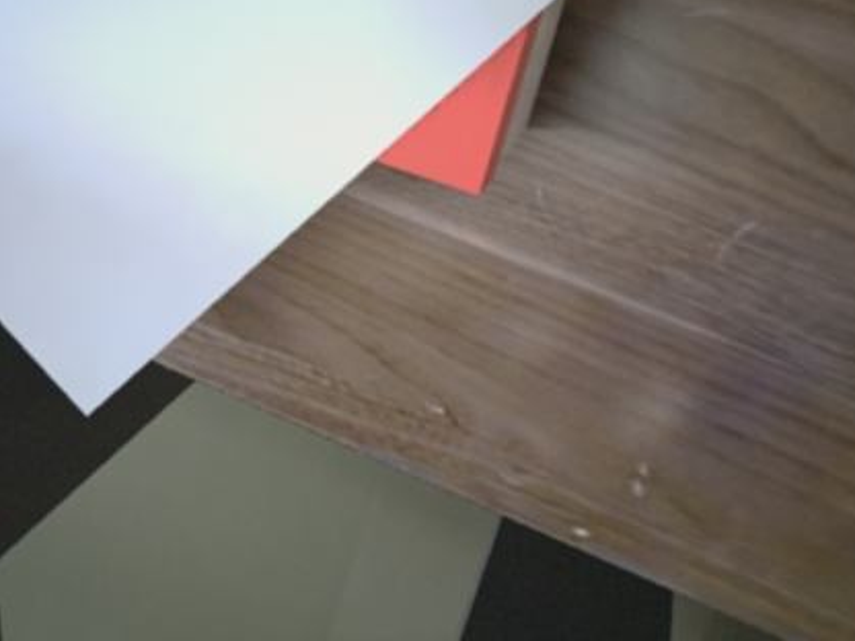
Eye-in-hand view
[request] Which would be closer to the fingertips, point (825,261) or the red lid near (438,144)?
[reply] The red lid near (438,144)
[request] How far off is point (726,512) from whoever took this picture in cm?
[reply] ~37 cm
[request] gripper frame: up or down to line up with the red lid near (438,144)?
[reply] Up
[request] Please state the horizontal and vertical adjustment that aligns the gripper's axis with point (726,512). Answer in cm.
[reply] 12 cm to the right and 10 cm down
